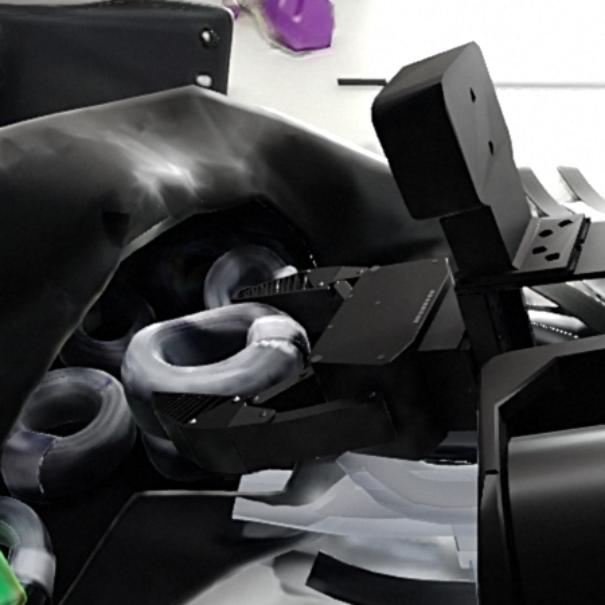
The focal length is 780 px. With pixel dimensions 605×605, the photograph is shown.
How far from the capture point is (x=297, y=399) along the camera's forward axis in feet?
1.12

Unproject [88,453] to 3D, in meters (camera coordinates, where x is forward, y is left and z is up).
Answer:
(0.455, 0.128, -0.090)

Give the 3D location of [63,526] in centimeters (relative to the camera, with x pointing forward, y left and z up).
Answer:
(45.4, 14.3, -13.4)

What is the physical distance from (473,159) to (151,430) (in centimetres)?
21.5

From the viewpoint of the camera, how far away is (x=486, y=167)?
275mm

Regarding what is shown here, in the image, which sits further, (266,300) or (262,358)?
(266,300)

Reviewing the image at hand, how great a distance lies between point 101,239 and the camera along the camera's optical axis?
1.345 ft

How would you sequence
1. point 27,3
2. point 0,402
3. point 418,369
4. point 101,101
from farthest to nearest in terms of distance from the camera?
point 101,101 > point 27,3 > point 0,402 > point 418,369

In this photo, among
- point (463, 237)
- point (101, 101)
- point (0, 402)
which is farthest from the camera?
point (101, 101)

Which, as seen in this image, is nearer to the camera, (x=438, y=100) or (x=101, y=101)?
(x=438, y=100)

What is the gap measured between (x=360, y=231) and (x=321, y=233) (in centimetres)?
2.7

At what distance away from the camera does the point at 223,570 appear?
16.51 inches

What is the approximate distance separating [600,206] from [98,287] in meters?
0.54

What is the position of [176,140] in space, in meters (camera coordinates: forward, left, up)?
(0.537, 0.086, 0.110)

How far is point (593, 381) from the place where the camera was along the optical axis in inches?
10.49

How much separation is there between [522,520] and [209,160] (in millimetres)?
373

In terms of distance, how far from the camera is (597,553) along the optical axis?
203 millimetres

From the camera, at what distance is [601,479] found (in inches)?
8.38

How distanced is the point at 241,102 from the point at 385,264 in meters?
0.17

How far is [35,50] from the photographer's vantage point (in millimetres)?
788

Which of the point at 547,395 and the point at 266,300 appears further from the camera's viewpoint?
the point at 266,300

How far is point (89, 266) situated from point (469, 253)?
0.684 feet

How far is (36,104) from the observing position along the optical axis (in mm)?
803
